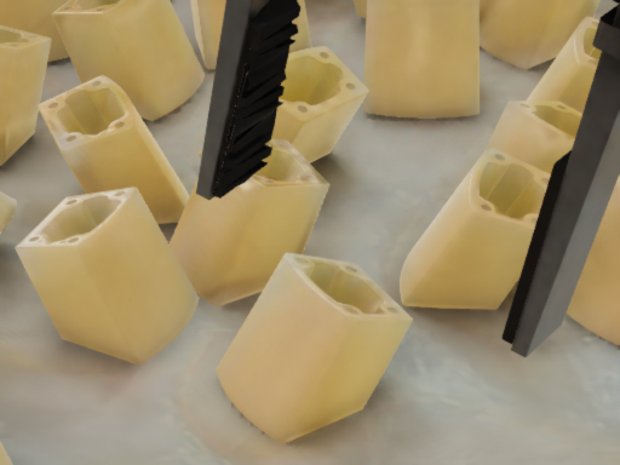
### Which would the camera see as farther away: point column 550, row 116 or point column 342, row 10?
point column 342, row 10

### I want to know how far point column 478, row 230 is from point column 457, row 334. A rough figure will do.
about 0.03 meters

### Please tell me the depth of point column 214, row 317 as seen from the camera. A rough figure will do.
about 0.68 meters

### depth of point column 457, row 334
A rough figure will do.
about 0.67 meters

